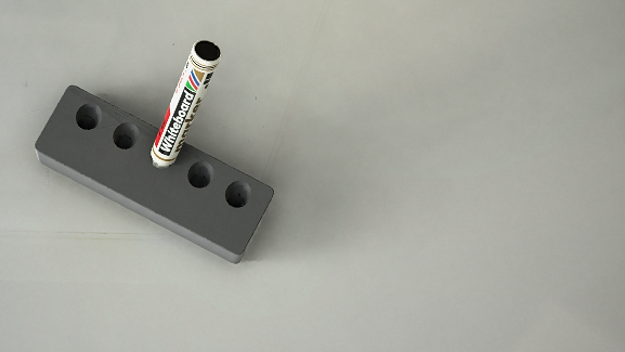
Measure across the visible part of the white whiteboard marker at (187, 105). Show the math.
True size ≈ 1.6 cm
Edges: (172, 99), (197, 109)
Size in the image = √((197 - 172)² + (109 - 99)²) = 27 px
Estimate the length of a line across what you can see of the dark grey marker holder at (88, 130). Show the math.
True size ≈ 14.6 cm
Edges: (48, 119), (258, 228)
Size in the image = √((258 - 48)² + (228 - 119)²) = 237 px
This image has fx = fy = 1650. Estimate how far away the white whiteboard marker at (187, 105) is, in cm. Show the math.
Distance = focal length × true size / size in the image = 1650 × 1.6 / 27 = 97.8 cm
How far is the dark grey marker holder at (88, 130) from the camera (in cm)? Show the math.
Distance = focal length × true size / size in the image = 1650 × 14.6 / 237 = 101.6 cm
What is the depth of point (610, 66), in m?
1.093
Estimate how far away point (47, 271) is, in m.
1.034
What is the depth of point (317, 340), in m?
1.036
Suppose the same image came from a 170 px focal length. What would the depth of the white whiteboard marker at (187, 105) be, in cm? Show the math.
Distance = focal length × true size / size in the image = 170 × 1.6 / 27 = 10.1 cm
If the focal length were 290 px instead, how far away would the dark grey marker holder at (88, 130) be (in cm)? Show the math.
Distance = focal length × true size / size in the image = 290 × 14.6 / 237 = 17.9 cm
